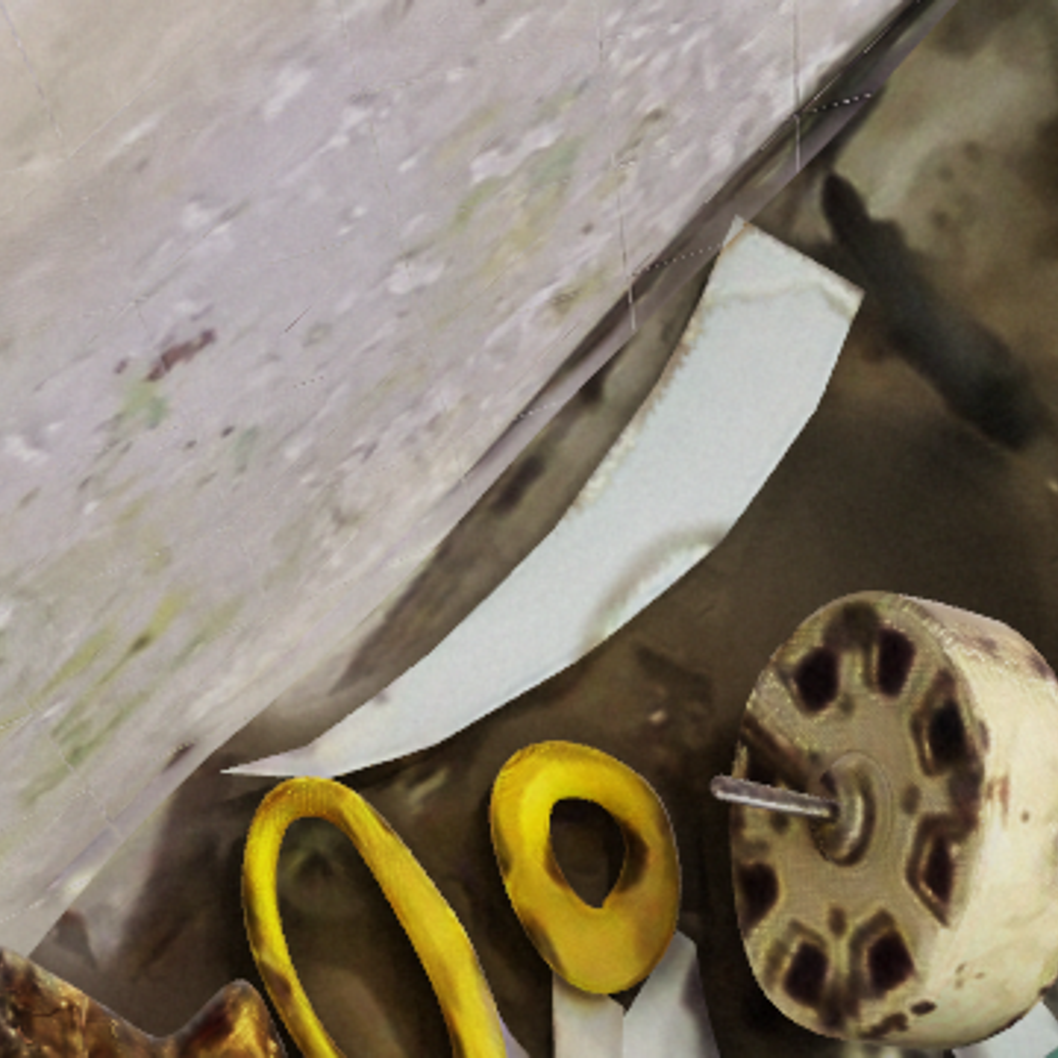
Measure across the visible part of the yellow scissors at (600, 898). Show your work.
Actual span ≈ 6.0 cm
Endpoints: (553, 741), (628, 990)
Span in the image = √((628 − 553)² + (990 − 741)²) = 260 px
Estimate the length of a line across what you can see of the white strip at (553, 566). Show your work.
Actual span ≈ 16.7 cm
Endpoints: (368, 767), (828, 269)
Span in the image = √((828 − 368)² + (767 − 269)²) = 678 px
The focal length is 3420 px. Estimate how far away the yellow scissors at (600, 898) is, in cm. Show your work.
Distance from the camera = focal length × actual span / span in the image = 3420 × 6.0 / 260 = 78.9 cm
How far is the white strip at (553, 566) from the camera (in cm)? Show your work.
Distance from the camera = focal length × actual span / span in the image = 3420 × 16.7 / 678 = 84.2 cm
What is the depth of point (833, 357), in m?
0.83
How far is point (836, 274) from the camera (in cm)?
83.8
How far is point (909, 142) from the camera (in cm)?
84.9
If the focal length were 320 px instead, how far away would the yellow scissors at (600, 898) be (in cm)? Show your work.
Distance from the camera = focal length × actual span / span in the image = 320 × 6.0 / 260 = 7.4 cm
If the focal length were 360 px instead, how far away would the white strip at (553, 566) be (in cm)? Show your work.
Distance from the camera = focal length × actual span / span in the image = 360 × 16.7 / 678 = 8.9 cm
